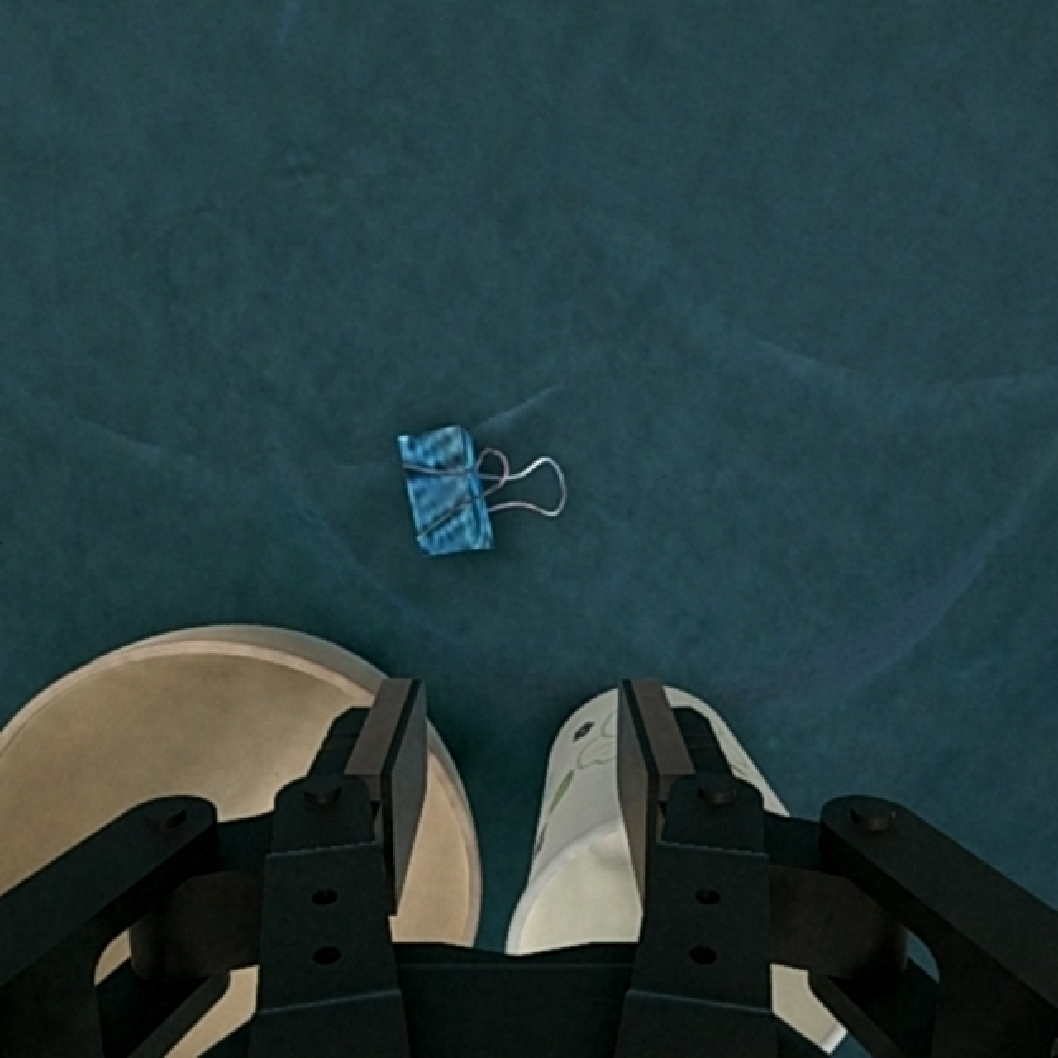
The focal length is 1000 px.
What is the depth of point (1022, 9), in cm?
23.1
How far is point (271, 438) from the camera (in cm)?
25.6
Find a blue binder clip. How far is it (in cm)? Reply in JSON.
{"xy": [452, 488], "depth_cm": 24.9}
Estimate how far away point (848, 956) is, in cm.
12.2
